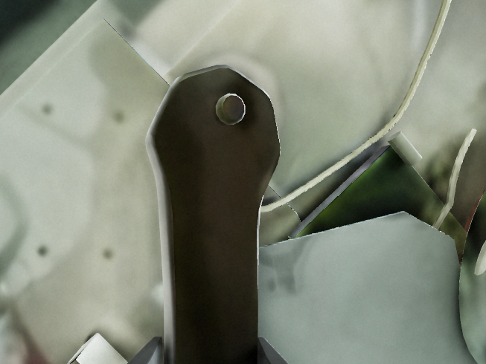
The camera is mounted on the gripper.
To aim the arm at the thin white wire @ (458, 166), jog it 11 centimeters to the right and 7 centimeters up.
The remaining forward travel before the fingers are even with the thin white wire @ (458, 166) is 3 centimeters.
